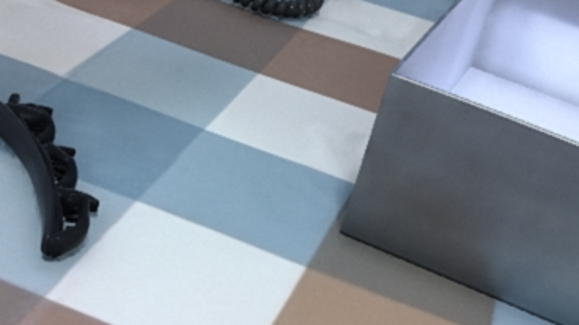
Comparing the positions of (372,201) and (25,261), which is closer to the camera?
(25,261)

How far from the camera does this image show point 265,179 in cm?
40.3

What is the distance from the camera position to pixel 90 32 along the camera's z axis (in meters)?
0.480

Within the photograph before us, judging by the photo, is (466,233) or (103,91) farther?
(103,91)

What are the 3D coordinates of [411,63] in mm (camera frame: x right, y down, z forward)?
(43, -35, 376)

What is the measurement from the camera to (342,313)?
0.343 metres

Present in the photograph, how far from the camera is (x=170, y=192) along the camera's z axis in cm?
38.1

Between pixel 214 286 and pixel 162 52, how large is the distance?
0.557 feet

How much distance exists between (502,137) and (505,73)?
19.2cm

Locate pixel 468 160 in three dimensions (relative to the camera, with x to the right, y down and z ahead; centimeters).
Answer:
(5.9, 0.0, 35.3)

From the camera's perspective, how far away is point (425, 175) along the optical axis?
1.183ft

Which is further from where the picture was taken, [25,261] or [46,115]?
[46,115]

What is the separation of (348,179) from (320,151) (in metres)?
0.021

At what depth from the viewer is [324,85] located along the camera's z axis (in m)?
0.487

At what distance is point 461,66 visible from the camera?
504 millimetres

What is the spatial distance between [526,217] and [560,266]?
2.0 centimetres

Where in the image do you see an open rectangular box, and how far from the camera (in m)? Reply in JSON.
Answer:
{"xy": [518, 91], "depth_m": 0.522}

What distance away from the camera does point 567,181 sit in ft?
1.124
